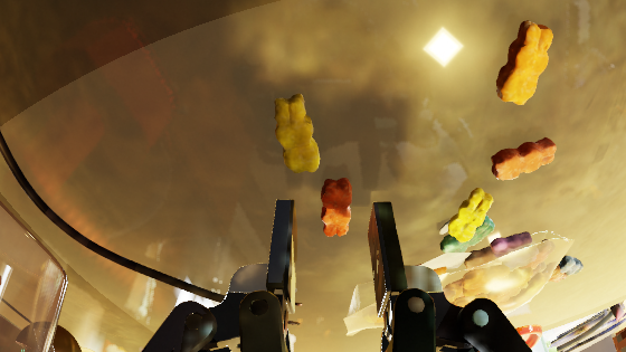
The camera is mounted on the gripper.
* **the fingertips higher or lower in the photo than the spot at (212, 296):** Higher
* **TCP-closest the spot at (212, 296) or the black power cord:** The spot at (212, 296)
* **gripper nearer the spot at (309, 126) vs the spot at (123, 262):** The spot at (309, 126)
